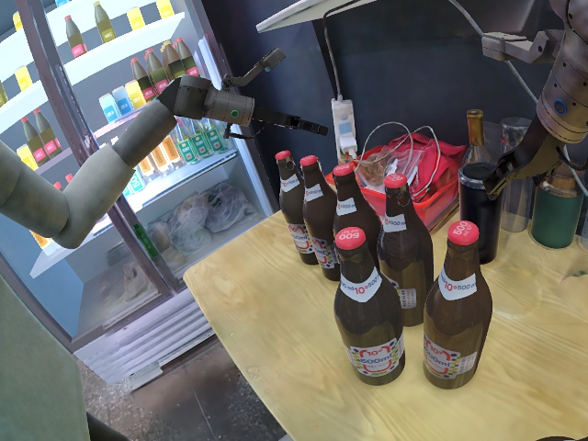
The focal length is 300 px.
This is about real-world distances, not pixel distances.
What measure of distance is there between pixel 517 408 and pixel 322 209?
0.405 meters

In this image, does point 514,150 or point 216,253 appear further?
point 216,253

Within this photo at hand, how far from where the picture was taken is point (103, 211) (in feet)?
1.469

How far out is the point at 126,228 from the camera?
1.034 metres

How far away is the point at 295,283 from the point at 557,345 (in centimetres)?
47.5

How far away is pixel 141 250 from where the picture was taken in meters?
1.092

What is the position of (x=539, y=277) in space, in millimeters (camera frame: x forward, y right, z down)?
(385, 411, 94)

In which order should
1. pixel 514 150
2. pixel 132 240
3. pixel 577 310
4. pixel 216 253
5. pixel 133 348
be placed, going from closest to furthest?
pixel 514 150 < pixel 577 310 < pixel 216 253 < pixel 132 240 < pixel 133 348

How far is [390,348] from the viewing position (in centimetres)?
30.8

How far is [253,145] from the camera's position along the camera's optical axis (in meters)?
1.192

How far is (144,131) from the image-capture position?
1.471 ft

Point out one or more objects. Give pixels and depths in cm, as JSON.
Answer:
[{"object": "green canister", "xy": [557, 213], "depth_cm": 38.0}, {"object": "glass door fridge", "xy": [118, 356], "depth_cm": 116.9}, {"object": "brown beer bottle", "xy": [363, 319], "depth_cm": 28.3}]

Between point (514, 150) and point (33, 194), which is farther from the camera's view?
point (33, 194)

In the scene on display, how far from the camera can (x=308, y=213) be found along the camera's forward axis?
0.489m

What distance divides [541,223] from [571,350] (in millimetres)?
239

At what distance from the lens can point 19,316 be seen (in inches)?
6.11

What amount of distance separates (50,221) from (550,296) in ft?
2.597

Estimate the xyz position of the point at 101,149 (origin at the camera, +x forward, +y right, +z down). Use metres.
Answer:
(0.432, -0.325, -0.120)
